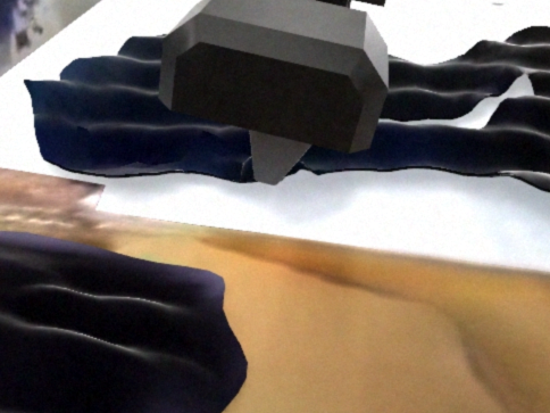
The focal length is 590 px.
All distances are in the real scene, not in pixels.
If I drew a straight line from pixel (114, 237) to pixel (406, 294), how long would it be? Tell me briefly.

I get 12.4 cm.

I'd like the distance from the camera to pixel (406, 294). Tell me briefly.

About 23.1 cm from the camera.

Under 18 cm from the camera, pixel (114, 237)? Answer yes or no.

No.

